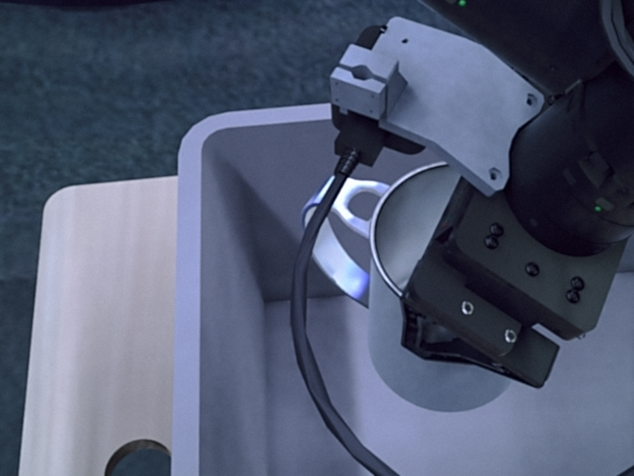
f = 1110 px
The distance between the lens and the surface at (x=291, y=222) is 75 centimetres.
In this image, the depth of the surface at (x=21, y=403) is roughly 147 centimetres.
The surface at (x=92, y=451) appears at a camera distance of 76 centimetres.
